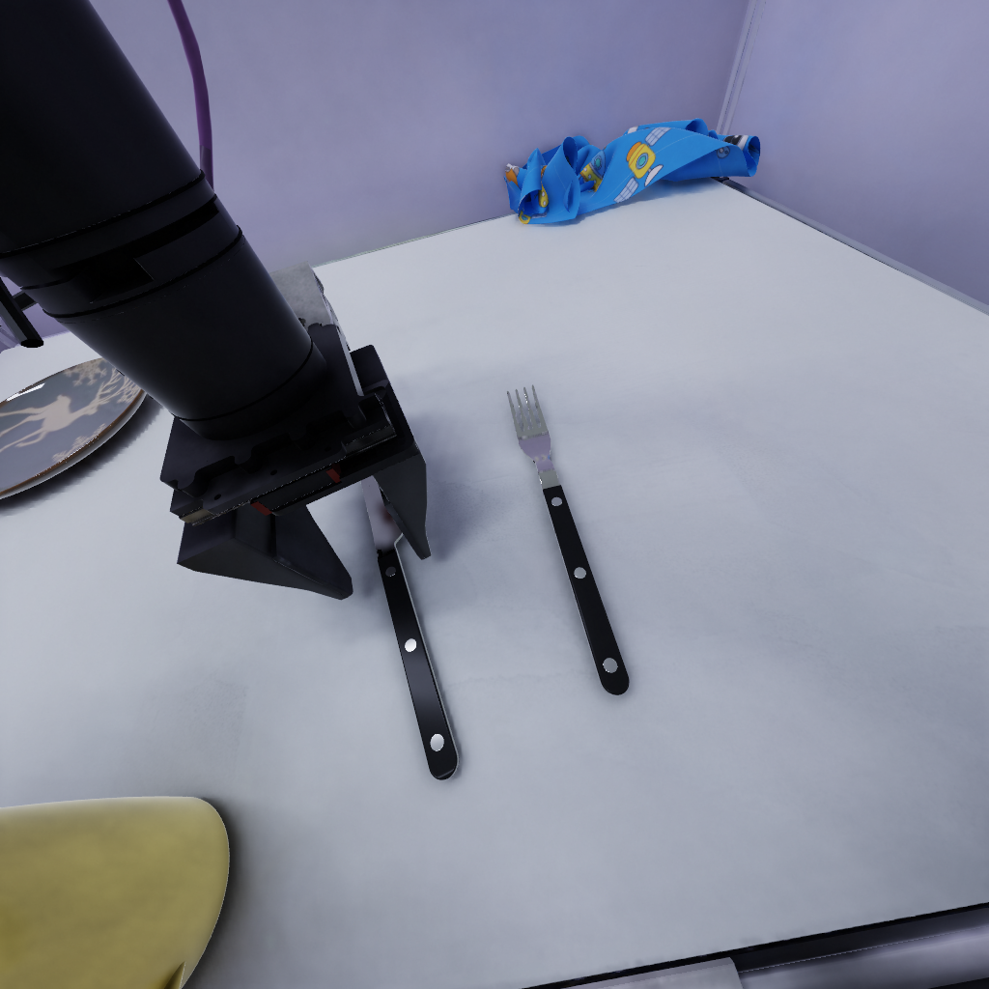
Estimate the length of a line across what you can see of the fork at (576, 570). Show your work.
Actual span ≈ 17.3 cm
Endpoints: (531, 429), (617, 695)
Span in the image = √((617 - 531)² + (695 - 429)²) = 280 px
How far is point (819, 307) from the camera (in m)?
0.286
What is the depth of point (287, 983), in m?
0.127
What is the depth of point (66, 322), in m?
0.091
